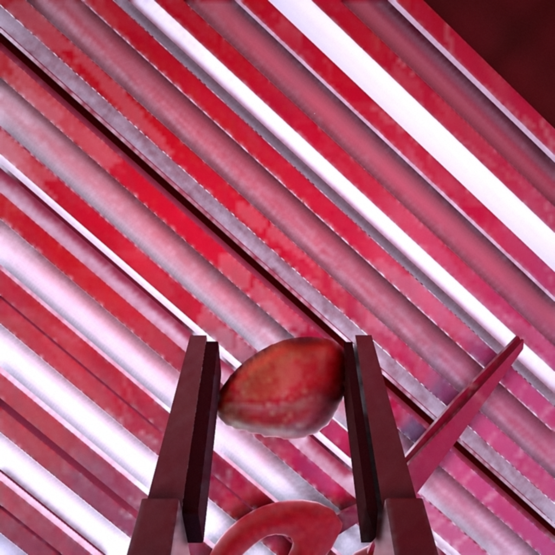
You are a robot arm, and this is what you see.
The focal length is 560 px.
> Judge whether the long ribbed slab at [161, 105] lies more than 30 cm away from the camera. Return a boolean.
False
> Find the real distance, not the image one, between the long ribbed slab at [161, 105] and the spot at [471, 553].
18.9 cm.
> Give the 3D distance separating the spot at [357, 176] and the red handled scissors at [279, 518].
11.3 cm.
> In this image, which is closer: the spot at [252, 249] or the red handled scissors at [279, 518]?
The red handled scissors at [279, 518].
> the spot at [549, 99] further from lens than the spot at [323, 245]
Return a boolean.
True
